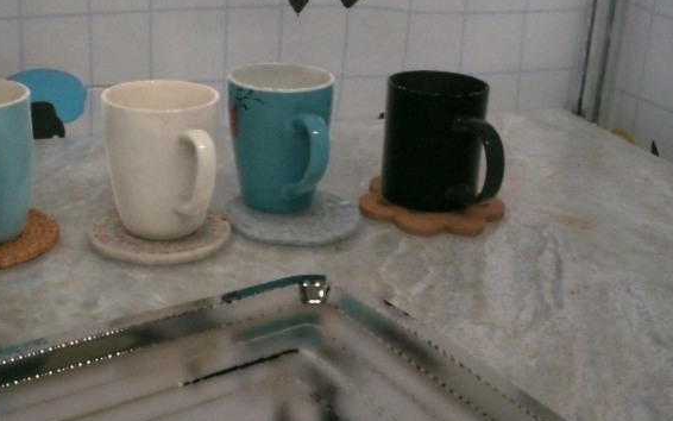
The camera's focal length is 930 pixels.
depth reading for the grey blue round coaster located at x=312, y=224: 70.6 cm
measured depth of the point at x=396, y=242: 70.1 cm
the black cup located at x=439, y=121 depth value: 70.6 cm
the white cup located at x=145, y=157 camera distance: 62.0 cm
